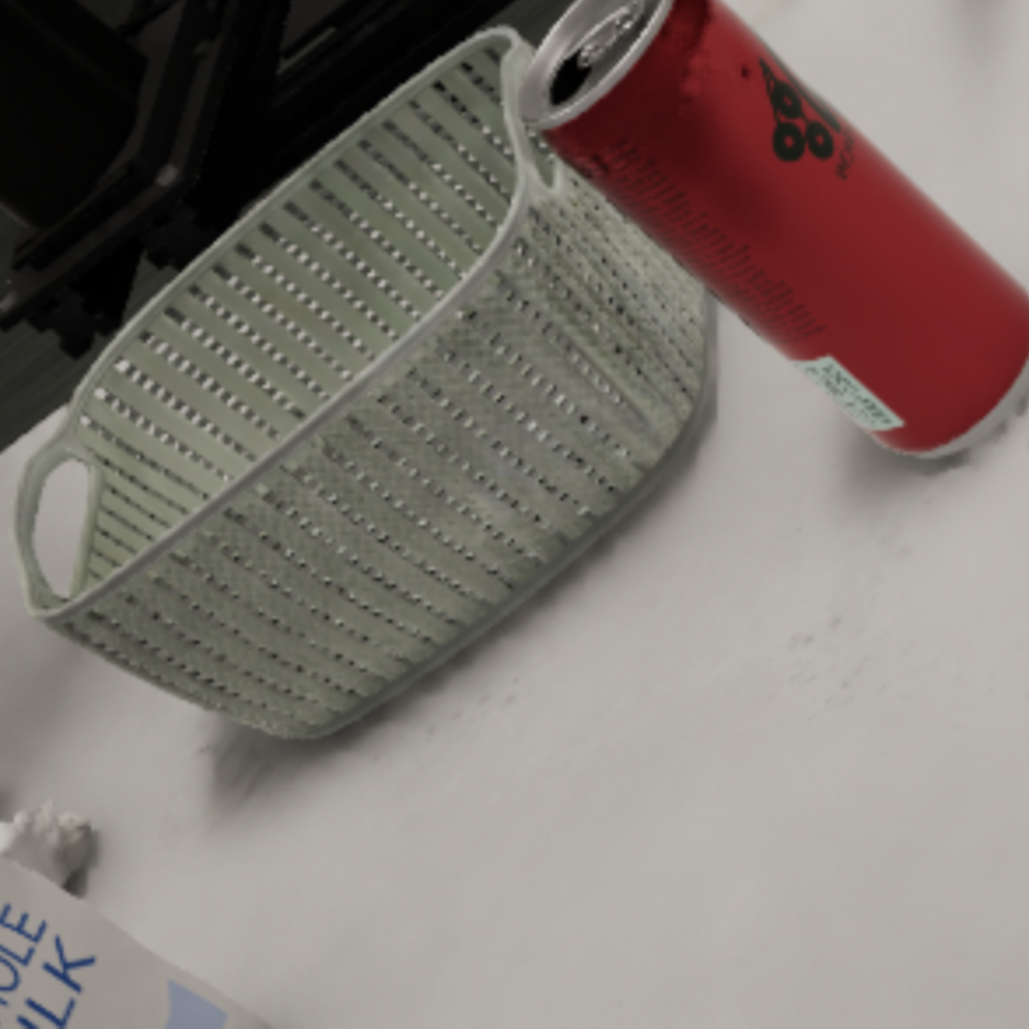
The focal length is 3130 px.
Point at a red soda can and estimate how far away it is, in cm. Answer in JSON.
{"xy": [740, 113], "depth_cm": 76.2}
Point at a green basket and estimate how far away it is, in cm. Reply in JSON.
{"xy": [285, 582], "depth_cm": 90.3}
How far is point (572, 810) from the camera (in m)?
0.837
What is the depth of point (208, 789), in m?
0.994
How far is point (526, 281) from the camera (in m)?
0.870
